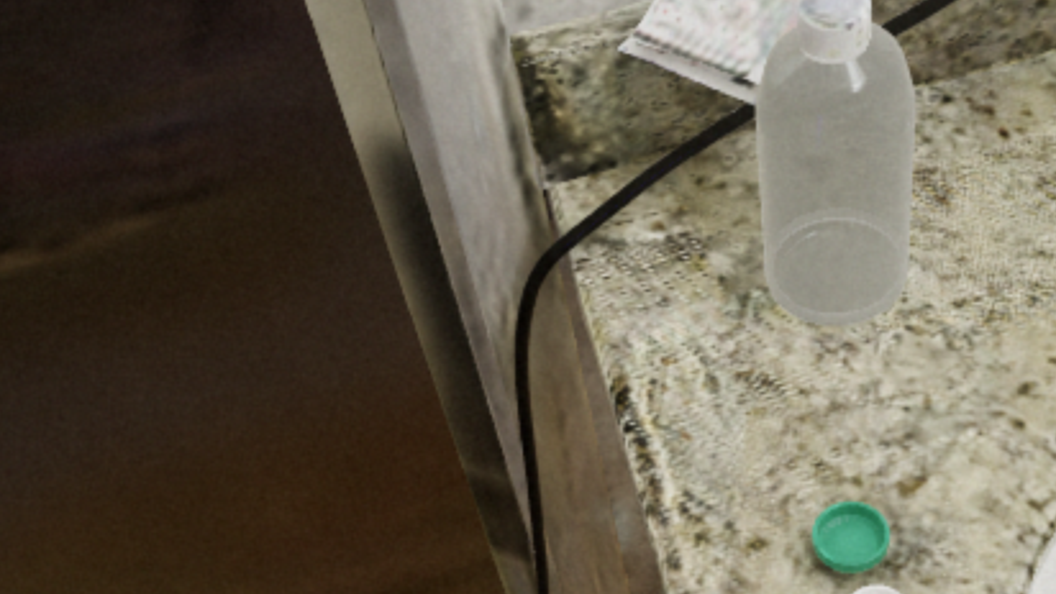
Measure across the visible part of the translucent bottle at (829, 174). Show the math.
Real span ≈ 6.4 cm
Edge pixels: (759, 174), (912, 174)
Span in the image = 912 - 759 = 153 px
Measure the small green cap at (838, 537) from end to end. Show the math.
Real span ≈ 3.1 cm
Edge pixels: (812, 537), (888, 537)
Span in the image = 888 - 812 = 76 px
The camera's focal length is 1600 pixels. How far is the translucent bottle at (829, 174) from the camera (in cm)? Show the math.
Distance = focal length × real span / span in the image = 1600 × 6.4 / 153 = 66.9 cm
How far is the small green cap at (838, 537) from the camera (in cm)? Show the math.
Distance = focal length × real span / span in the image = 1600 × 3.1 / 76 = 65.3 cm
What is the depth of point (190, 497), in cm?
187.5
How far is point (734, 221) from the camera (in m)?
0.78
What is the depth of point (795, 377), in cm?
72.2
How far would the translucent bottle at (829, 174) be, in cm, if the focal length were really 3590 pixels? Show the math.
Distance = focal length × real span / span in the image = 3590 × 6.4 / 153 = 150.2 cm
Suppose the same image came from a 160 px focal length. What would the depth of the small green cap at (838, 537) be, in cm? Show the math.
Distance = focal length × real span / span in the image = 160 × 3.1 / 76 = 6.5 cm
